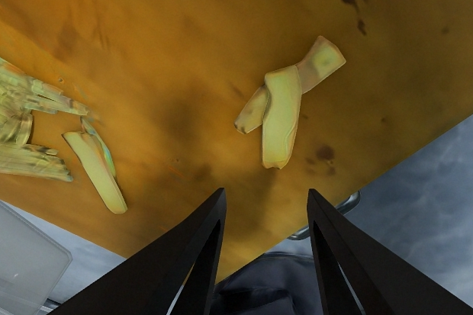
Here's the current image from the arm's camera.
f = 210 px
Query: Say the depth of the yellow food slice at column 285, row 104.
Result: Maybe 0.130 metres.
Query: Quick check: width of the yellow food slice at column 285, row 104?
Result: Around 0.023 metres across.
